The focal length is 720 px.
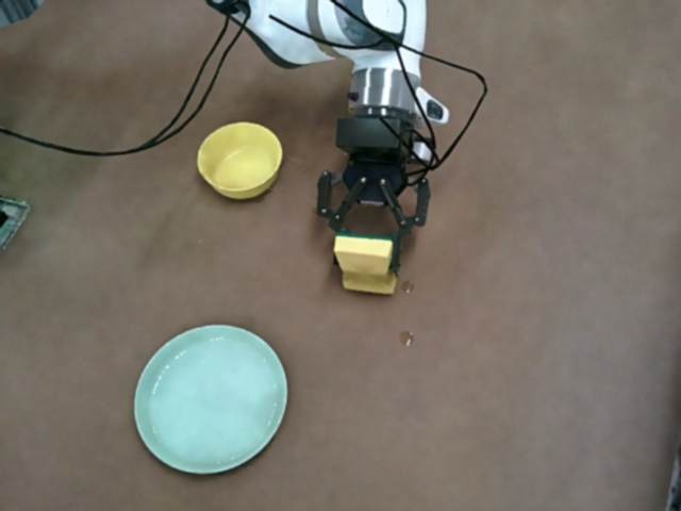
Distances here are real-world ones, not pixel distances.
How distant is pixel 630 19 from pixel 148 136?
2.630 feet

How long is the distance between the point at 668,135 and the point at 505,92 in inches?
9.71

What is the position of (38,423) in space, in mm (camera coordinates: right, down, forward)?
(-371, 206, 885)

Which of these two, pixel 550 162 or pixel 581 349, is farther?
pixel 550 162

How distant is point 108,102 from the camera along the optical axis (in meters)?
1.138

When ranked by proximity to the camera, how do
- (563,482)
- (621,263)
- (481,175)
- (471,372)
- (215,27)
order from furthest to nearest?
(215,27) → (481,175) → (621,263) → (471,372) → (563,482)

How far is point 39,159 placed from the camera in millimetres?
1088

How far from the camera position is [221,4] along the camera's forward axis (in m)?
0.825

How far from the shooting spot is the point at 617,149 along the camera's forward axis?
1.054 meters

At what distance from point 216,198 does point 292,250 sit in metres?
0.144

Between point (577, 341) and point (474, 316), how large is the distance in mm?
132

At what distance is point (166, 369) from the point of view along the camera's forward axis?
90.7cm

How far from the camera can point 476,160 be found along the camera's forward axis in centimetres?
105.4

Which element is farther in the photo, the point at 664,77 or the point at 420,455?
the point at 664,77

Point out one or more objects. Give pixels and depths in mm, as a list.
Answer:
- plate (208, 421): 873 mm
- small yellow dish (235, 159): 1068 mm

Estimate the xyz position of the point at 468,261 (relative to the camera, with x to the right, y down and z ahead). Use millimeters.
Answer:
(173, 8, 972)

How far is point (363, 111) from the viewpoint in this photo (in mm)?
903

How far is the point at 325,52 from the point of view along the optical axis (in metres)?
0.861
